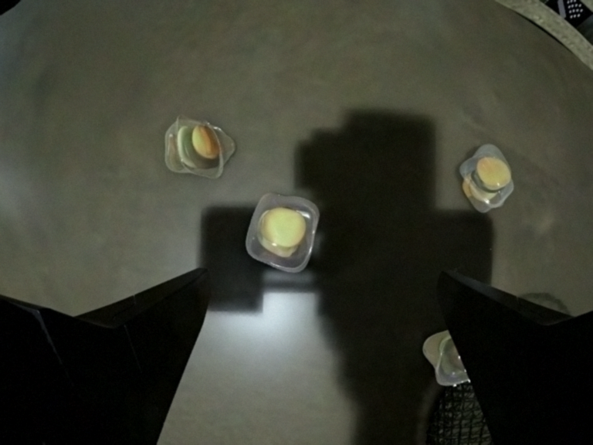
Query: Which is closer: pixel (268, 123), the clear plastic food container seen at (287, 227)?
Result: The clear plastic food container seen at (287, 227) sits closer.
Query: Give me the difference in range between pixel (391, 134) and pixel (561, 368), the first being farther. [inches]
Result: Looks like 6.1in.
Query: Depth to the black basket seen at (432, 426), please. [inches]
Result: About 6.8in from the camera.
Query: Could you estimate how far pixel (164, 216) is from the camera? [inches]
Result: That's 7.8in.
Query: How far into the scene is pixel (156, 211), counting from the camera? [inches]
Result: I'd say 7.8in.
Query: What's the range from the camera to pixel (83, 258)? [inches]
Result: About 7.8in.
